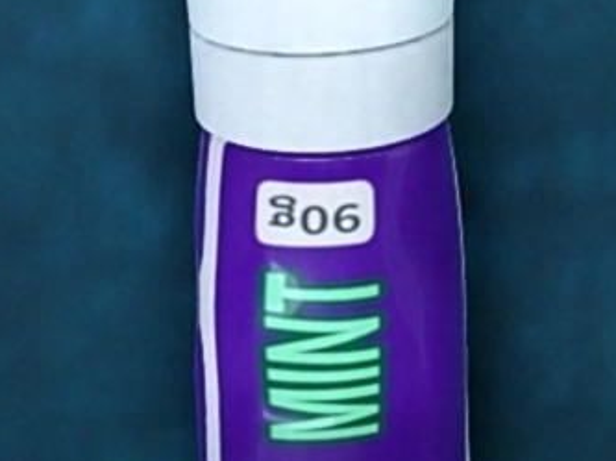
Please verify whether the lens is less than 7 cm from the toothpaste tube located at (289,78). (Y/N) N
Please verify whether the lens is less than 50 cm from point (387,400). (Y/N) Y
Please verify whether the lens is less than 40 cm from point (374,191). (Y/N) Y
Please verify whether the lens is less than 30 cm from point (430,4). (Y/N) Y
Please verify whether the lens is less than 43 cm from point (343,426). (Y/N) Y
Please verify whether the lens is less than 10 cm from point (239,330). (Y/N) N
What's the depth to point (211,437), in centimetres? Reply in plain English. Estimated at 20.4 cm.
